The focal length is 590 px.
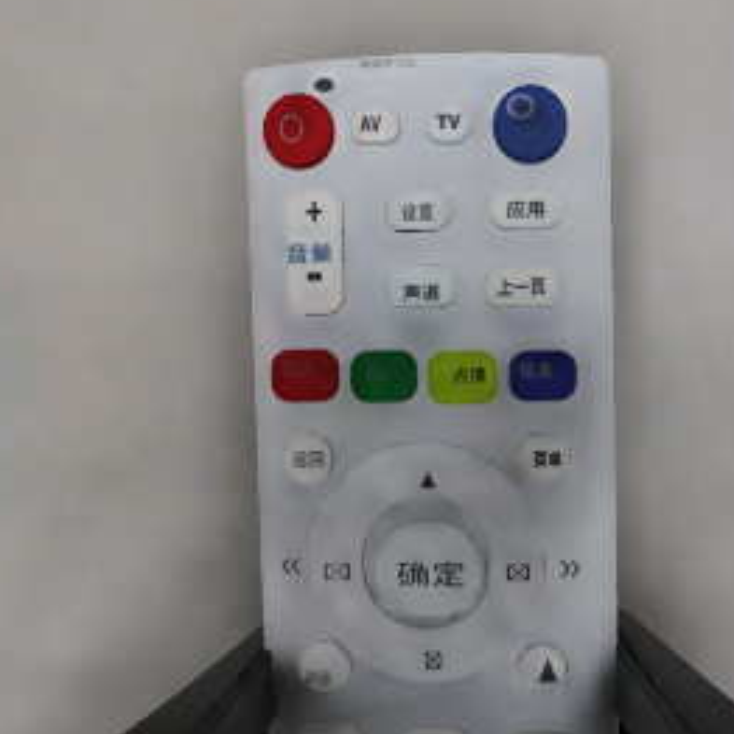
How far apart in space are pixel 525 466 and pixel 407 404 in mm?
17

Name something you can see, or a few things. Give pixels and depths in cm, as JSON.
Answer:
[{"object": "long white remote", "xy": [385, 631], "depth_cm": 7.6}]

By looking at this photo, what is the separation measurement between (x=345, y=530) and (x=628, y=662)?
0.131 ft

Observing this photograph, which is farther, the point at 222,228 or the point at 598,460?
the point at 222,228

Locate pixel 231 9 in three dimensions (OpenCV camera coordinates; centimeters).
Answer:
(-2.1, -5.9, 10.8)

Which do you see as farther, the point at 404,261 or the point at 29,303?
the point at 29,303

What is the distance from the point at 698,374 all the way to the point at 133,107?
0.346ft

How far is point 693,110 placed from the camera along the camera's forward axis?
0.093 m

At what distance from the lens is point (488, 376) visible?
7.5cm

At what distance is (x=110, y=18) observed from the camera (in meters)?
0.112

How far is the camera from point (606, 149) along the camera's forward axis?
7.6 centimetres

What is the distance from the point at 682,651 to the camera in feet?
0.299

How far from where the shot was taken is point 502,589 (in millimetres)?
74

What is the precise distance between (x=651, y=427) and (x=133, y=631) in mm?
97

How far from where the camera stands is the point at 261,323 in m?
0.083

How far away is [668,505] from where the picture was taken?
0.303 ft

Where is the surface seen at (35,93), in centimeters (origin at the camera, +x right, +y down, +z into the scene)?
(-5.4, -4.5, 11.5)
